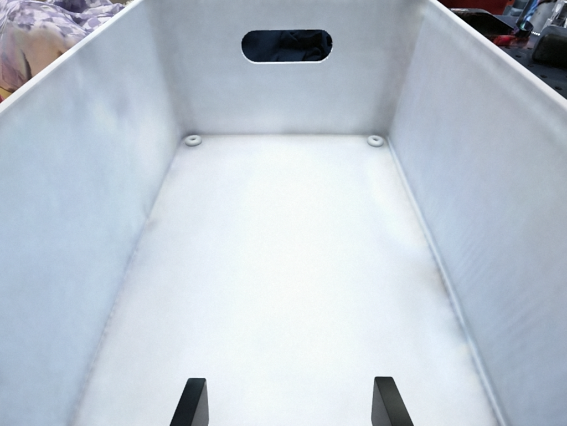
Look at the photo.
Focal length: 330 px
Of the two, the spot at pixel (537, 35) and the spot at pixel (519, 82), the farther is the spot at pixel (537, 35).
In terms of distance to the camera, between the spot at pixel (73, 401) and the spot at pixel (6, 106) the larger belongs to the spot at pixel (73, 401).
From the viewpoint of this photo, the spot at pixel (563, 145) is 166 mm away.
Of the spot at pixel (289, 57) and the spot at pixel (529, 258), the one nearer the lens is the spot at pixel (529, 258).
